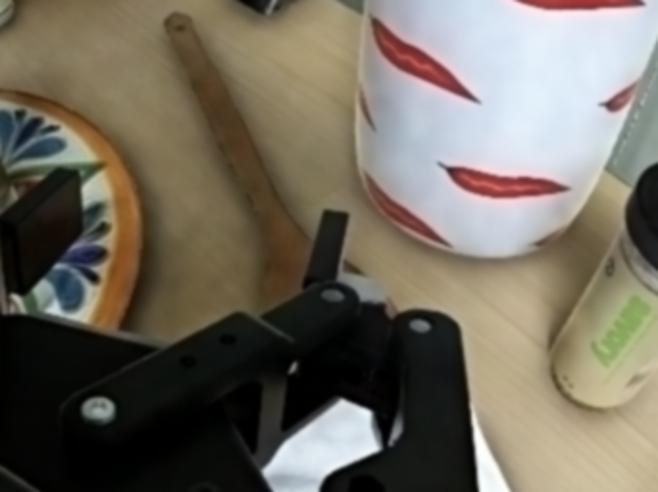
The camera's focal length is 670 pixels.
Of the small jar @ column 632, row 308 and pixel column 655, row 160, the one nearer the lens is the small jar @ column 632, row 308.
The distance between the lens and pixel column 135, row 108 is 38.6 cm.
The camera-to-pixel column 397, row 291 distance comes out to 31.3 cm.
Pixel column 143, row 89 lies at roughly 39.8 cm from the camera.
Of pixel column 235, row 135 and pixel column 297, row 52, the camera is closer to pixel column 235, row 135.
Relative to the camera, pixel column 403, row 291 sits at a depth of 31.3 cm.
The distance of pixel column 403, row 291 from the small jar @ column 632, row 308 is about 11.6 cm.
